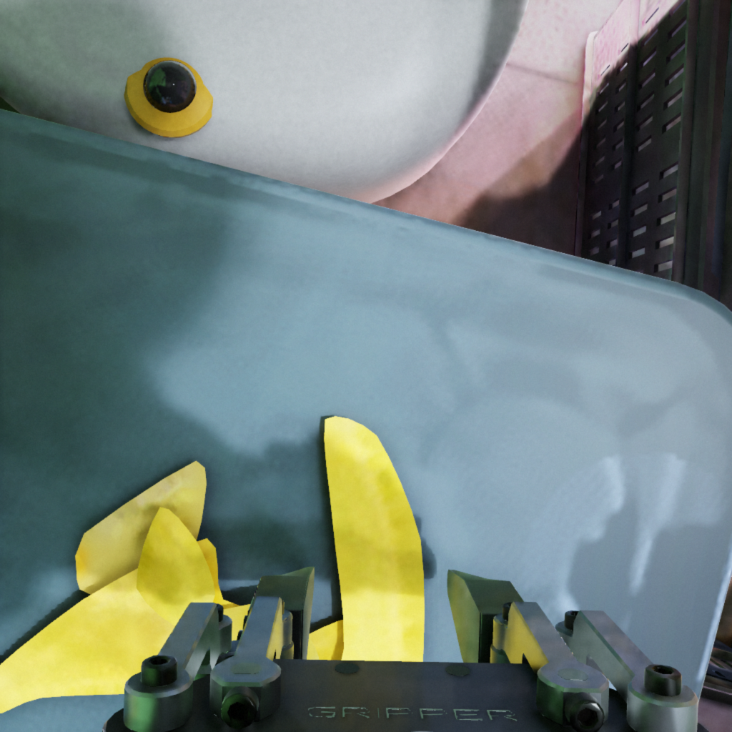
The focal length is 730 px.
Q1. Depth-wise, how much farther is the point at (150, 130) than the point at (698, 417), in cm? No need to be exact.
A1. 37

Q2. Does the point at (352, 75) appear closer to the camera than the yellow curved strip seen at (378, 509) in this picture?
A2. no

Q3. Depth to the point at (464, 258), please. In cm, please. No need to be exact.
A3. 24

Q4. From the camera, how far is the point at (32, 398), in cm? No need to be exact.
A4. 23

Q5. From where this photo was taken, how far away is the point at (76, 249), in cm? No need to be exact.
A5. 23

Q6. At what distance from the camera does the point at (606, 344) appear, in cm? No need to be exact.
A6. 24

